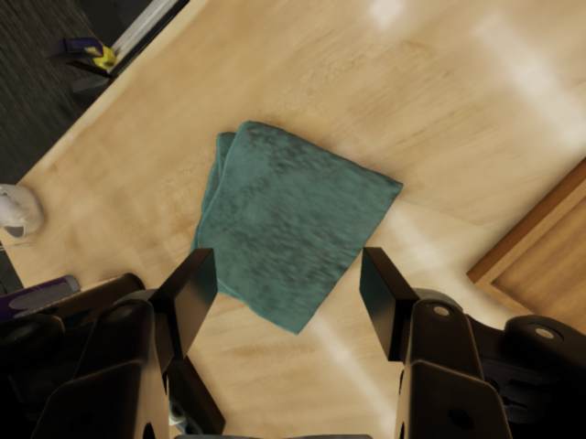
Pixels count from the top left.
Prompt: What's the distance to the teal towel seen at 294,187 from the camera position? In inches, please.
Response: That's 10.3 inches.

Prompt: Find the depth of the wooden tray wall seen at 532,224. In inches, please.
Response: The wooden tray wall seen at 532,224 sits about 8.1 inches away.

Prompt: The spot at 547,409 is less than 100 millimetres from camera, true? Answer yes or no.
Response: yes

